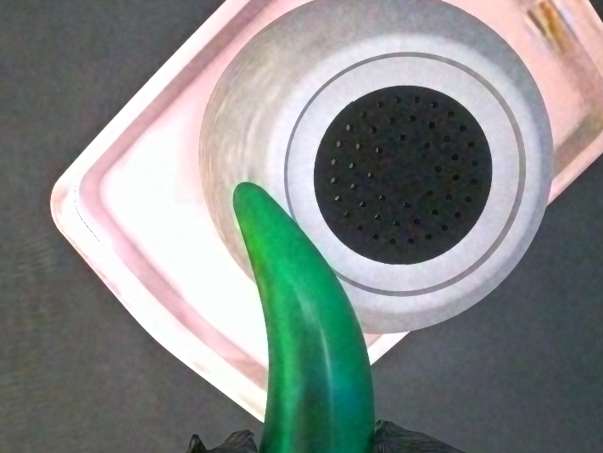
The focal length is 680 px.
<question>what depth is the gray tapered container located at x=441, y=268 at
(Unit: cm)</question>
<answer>18.9 cm</answer>
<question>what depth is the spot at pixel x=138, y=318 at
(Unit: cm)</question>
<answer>28.7 cm</answer>
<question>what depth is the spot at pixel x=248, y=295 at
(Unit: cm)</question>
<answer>29.9 cm</answer>
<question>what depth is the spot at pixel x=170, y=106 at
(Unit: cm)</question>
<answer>28.4 cm</answer>
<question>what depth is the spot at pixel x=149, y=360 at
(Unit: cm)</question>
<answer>30.2 cm</answer>
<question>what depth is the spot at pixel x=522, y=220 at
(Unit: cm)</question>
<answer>18.6 cm</answer>
